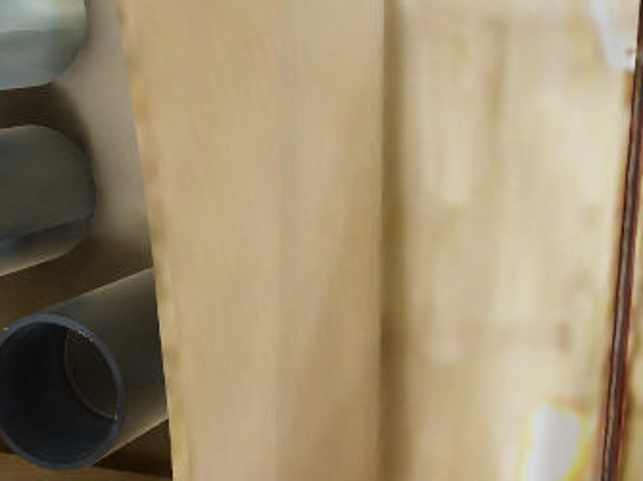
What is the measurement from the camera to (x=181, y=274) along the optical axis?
0.579 ft

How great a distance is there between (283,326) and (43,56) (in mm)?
89

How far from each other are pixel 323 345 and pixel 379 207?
42 mm

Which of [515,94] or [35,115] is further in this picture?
[35,115]

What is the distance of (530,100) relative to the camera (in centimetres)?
27.1

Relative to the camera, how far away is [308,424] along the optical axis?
242 millimetres

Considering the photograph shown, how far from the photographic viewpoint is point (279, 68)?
0.706ft

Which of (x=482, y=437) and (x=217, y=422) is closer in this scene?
(x=217, y=422)

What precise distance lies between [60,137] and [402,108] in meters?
0.071

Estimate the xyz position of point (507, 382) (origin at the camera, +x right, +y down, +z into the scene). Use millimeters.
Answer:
(35, 27, 280)

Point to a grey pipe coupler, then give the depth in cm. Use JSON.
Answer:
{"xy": [54, 376], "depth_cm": 27.7}

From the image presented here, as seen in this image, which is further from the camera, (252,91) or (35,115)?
(35,115)

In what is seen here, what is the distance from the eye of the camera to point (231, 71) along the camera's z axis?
0.197 m

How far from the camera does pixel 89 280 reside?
305 millimetres

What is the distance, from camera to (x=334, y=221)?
0.251 meters

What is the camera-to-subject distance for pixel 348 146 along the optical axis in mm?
256

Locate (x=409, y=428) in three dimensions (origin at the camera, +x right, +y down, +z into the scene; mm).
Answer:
(17, 37, 289)

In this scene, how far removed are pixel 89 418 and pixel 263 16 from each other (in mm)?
101
